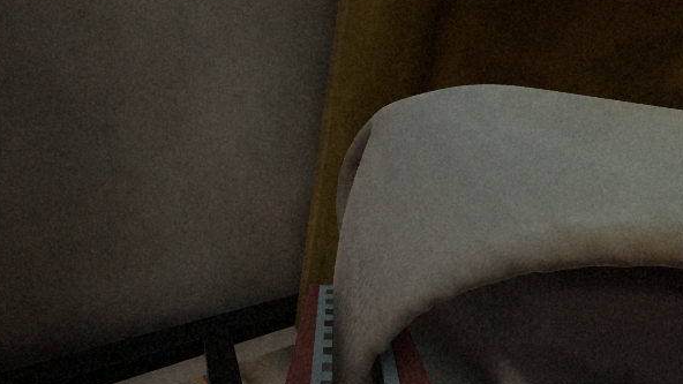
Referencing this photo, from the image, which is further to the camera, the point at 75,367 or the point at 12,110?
the point at 75,367

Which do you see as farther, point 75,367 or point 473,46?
point 75,367

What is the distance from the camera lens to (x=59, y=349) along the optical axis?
0.810 feet

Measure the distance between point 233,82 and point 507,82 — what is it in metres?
0.191

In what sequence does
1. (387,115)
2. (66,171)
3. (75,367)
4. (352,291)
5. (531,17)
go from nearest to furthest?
(352,291) < (387,115) < (531,17) < (66,171) < (75,367)

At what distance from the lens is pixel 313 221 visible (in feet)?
0.856

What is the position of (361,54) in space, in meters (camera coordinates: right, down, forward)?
(0.014, -0.098, 0.208)

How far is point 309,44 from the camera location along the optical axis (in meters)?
0.238

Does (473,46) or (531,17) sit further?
(473,46)

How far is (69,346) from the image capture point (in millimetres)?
250

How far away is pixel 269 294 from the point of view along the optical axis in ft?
1.105

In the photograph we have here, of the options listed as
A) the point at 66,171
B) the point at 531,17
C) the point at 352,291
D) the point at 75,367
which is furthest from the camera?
the point at 75,367

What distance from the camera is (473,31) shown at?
0.202m

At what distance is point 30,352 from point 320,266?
246 mm

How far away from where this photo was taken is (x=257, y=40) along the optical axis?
0.717ft

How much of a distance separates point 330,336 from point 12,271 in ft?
0.894

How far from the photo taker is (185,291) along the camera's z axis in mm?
281

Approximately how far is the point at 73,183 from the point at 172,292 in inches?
5.04

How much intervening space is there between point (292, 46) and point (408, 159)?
197 mm

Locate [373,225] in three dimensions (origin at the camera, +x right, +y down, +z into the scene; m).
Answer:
(0.008, 0.008, 0.072)

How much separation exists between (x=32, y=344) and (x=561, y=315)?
358 mm

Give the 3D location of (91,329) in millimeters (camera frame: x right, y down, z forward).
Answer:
(-219, 120, 253)

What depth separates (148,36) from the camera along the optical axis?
0.187 m
